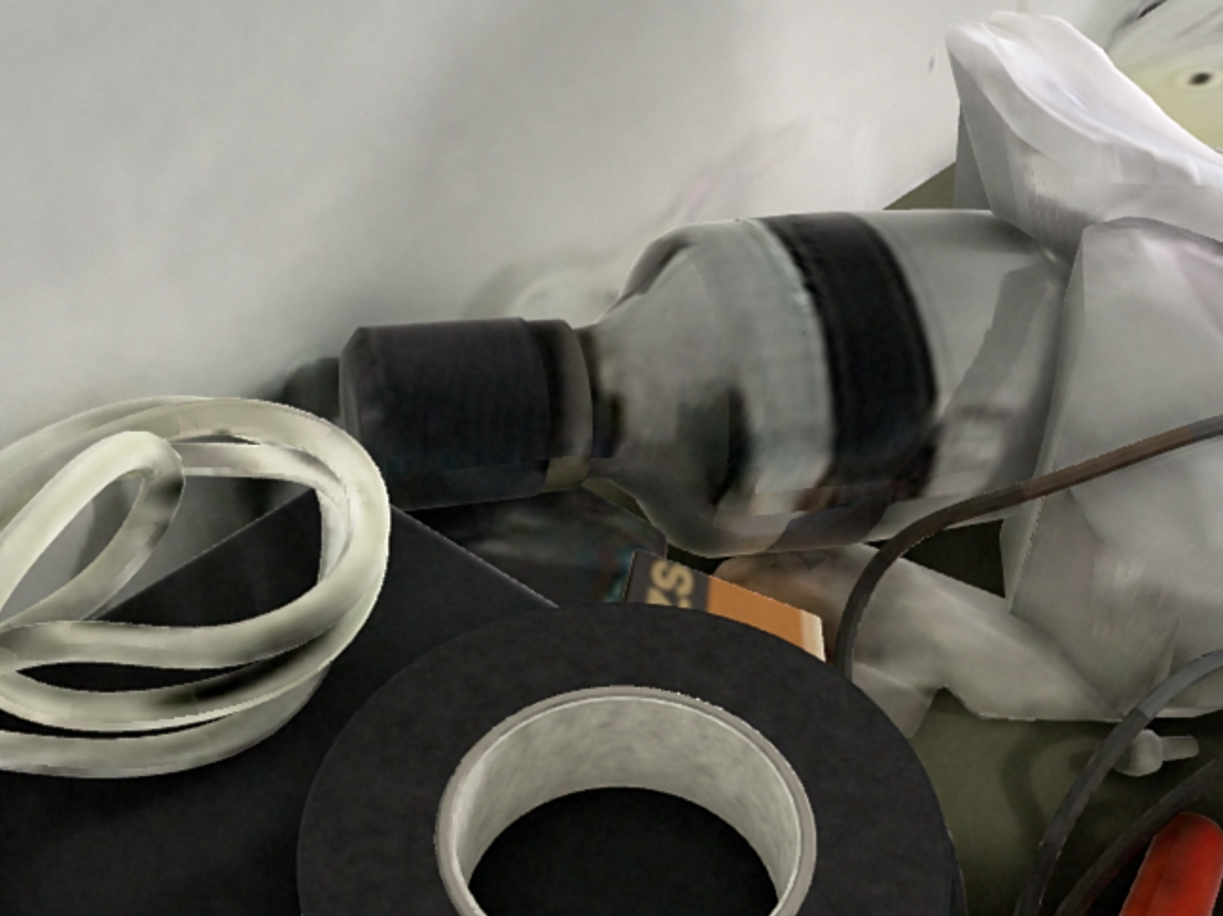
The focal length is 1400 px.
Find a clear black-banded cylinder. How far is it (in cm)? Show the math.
Position in the image: (743, 430)
Endpoints: (590, 399), (1056, 360)
Apparent size = √((1056 - 590)² + (399 - 360)²) = 468 px
Real size ≈ 9.7 cm
Distance from the camera = focal length · real size / apparent size = 1400 · 9.7 / 468 = 29.0 cm
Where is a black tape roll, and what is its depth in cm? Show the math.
Position in the image: (875, 848)
Endpoints: (297, 845), (950, 845)
Apparent size = 950 - 297 = 653 px
Real size ≈ 8.0 cm
Distance from the camera = focal length · real size / apparent size = 1400 · 8.0 / 653 = 17.2 cm
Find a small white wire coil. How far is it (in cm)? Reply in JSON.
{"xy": [6, 498], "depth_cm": 19.6}
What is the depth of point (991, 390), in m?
0.284
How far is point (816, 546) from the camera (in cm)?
30.2
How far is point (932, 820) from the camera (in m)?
0.176
